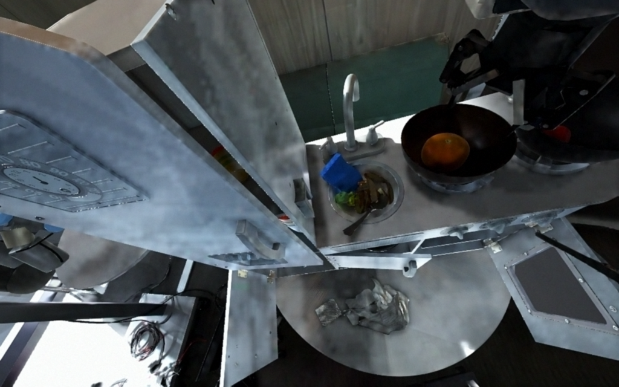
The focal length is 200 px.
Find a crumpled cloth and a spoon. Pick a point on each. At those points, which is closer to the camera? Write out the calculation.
Crumpled cloth: at (385, 310), depth ≈ 63.9 cm
Spoon: at (355, 225), depth ≈ 38.8 cm
Depths: 38.8 < 63.9
Closer: spoon
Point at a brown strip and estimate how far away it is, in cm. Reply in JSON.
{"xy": [389, 195], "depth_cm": 44.9}
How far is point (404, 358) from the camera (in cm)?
62.0
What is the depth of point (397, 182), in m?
0.428
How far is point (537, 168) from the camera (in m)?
0.363
